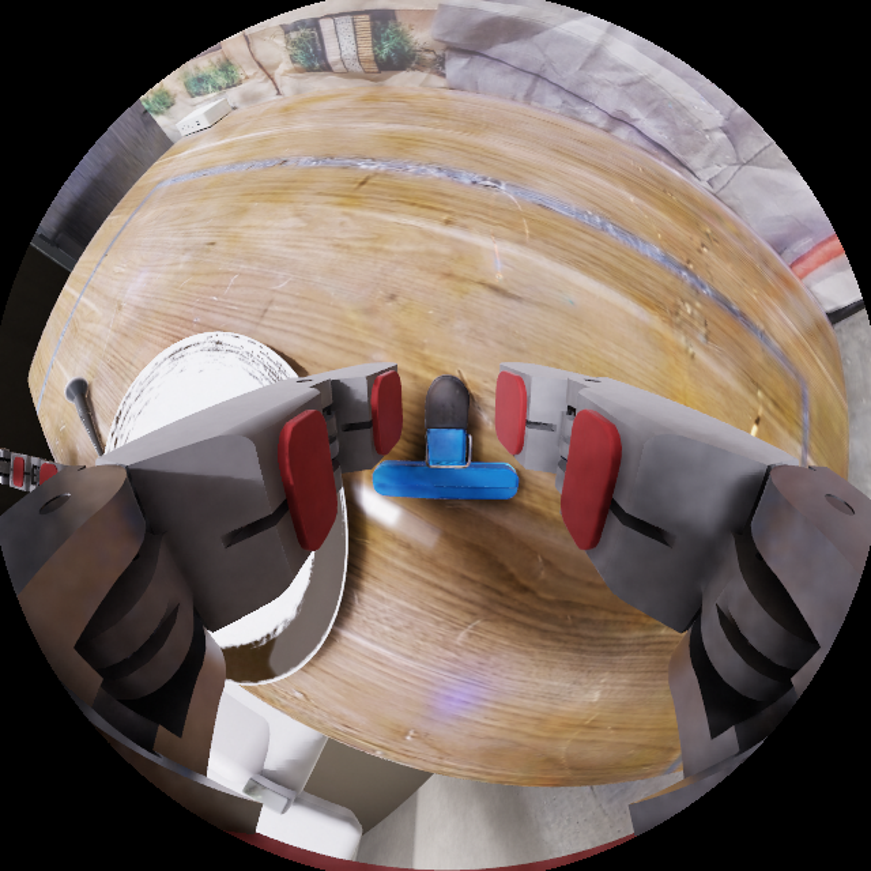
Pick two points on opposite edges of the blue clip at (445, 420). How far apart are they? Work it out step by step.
Physical span ≈ 6.6 cm
Endpoints: (445, 374), (445, 499)
Apparent span = 499 - 374 = 125 px
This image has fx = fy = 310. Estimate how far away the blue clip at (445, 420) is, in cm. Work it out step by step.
Depth = focal length × physical span / apparent span = 310 × 6.6 / 125 = 16.4 cm
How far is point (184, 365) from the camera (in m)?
0.181
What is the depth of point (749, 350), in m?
0.181
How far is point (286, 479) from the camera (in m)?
0.055
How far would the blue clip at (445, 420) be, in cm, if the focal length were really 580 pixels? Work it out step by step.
Depth = focal length × physical span / apparent span = 580 × 6.6 / 125 = 30.6 cm
